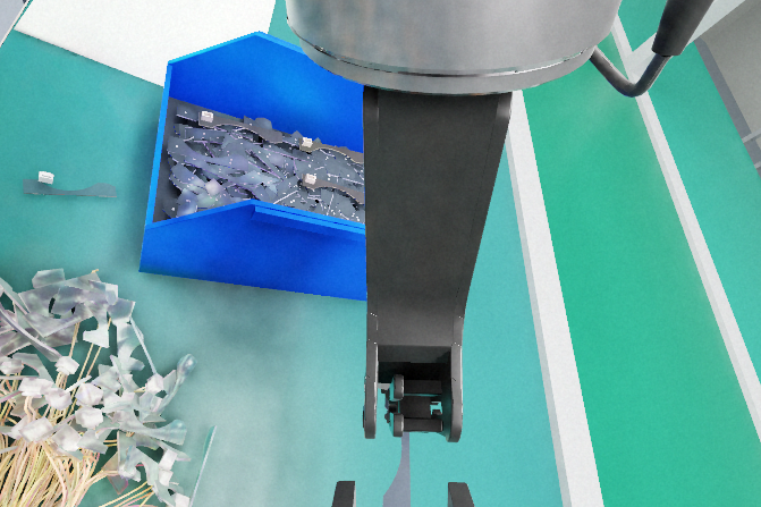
The three-part move needed to put the fingertips on the flat dark gray strip at (28, 186) is 21.4 cm to the left, 11.9 cm up and 10.7 cm forward.
The along-axis distance from the fingertips to the point at (138, 441) works out to 4.4 cm.
Relative to where the gripper currently aims, the point at (172, 155) lies 13.8 cm to the left and 13.7 cm up.
Centering the tool tip on the point at (138, 441) calls for a sideways translation of 13.1 cm to the left.
The in-plane displacement between the gripper axis and the point at (351, 177) amounts to 3.2 cm to the left and 12.5 cm up.
The approach depth from the fingertips to the point at (172, 155) is about 13.1 cm.
The depth at the point at (351, 177) is 33.4 cm.
